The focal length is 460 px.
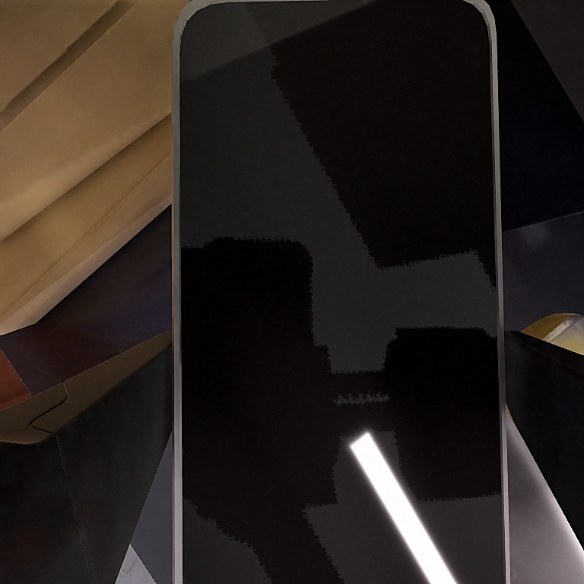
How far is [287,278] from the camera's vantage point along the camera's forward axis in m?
0.099

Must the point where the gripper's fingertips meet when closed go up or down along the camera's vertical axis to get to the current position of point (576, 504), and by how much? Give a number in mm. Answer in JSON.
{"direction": "down", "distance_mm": 24}

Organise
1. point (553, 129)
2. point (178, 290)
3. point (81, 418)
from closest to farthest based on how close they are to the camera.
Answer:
point (81, 418)
point (178, 290)
point (553, 129)

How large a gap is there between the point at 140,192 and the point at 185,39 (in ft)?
0.577

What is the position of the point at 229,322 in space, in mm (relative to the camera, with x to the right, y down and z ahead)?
(-13, 7, 98)

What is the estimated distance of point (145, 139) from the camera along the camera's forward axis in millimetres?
251

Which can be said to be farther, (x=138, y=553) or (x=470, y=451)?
(x=138, y=553)

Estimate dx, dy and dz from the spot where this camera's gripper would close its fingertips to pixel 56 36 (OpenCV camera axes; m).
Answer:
(-0.094, -0.107, 0.052)

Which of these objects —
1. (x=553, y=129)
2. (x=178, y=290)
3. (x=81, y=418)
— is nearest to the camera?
(x=81, y=418)

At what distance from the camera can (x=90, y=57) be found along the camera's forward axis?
0.584 ft

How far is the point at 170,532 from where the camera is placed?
13.21 inches

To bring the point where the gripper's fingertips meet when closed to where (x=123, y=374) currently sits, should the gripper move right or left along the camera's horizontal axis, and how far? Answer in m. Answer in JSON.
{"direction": "left", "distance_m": 0.040}

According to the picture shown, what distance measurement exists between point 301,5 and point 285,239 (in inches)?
2.02

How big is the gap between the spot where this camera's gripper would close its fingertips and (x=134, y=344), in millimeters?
254

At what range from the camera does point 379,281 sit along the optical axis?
10.2 centimetres

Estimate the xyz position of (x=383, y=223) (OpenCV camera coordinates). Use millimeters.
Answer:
(20, -15, 102)

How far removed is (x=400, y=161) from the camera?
0.103 m

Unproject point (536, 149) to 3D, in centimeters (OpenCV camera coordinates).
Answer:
(9.9, -5.8, 18.5)

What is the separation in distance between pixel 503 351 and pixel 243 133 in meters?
0.076

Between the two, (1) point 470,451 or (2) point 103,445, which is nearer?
(2) point 103,445

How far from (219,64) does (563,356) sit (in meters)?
0.093

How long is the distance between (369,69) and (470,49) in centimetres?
2.4

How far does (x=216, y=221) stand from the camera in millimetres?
98

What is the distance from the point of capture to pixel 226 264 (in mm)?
98

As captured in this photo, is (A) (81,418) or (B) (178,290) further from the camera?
(B) (178,290)

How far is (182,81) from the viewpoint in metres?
0.097

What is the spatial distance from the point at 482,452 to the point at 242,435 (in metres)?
0.054
